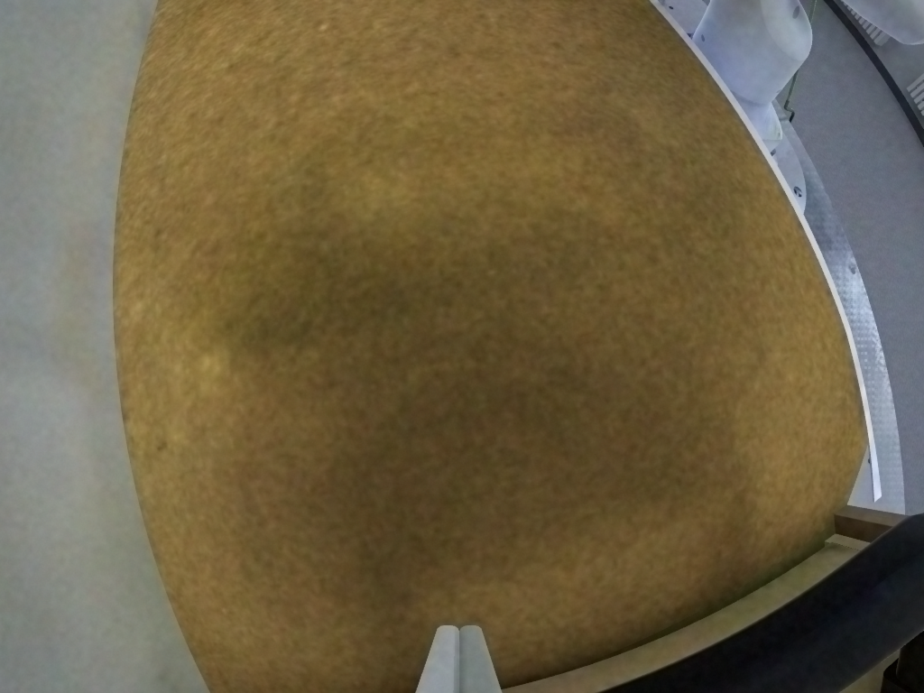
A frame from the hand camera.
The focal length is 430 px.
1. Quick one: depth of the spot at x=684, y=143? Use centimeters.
Around 24.8 centimeters.
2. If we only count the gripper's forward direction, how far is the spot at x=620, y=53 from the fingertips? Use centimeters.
Around 16.3 centimeters.
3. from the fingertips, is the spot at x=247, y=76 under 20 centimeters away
Nope.
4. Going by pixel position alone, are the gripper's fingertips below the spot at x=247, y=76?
Yep.
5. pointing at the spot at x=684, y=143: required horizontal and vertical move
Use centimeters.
15.3 centimeters to the right and 22.0 centimeters up.
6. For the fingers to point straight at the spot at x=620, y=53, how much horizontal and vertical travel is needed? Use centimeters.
12.1 centimeters to the right and 30.4 centimeters up.
